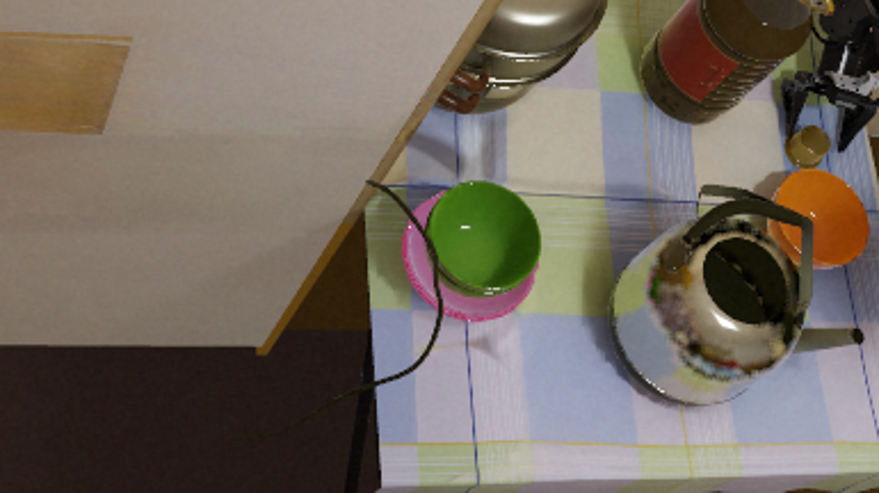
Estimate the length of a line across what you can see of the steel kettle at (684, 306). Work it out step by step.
True size ≈ 28.3 cm
Opposite edges: (612, 338), (812, 252)
Size in pixels = √((812 - 612)² + (338 - 252)²) = 218 px
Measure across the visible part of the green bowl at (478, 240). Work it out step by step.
True size ≈ 15.0 cm
Opposite edges: (466, 182), (504, 289)
Size in pixels = √((504 - 466)² + (289 - 182)²) = 114 px
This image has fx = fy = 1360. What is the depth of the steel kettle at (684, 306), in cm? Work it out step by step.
Depth = focal length · true size / size in pixels = 1360 · 28.3 / 218 = 176.6 cm
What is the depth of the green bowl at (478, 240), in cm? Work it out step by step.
Depth = focal length · true size / size in pixels = 1360 · 15.0 / 114 = 178.9 cm
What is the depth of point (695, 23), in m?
1.872
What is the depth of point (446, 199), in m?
1.750
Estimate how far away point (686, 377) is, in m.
1.731
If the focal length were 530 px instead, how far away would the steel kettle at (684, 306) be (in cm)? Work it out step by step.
Depth = focal length · true size / size in pixels = 530 · 28.3 / 218 = 68.8 cm
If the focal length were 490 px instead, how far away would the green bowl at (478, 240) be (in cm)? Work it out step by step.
Depth = focal length · true size / size in pixels = 490 · 15.0 / 114 = 64.5 cm
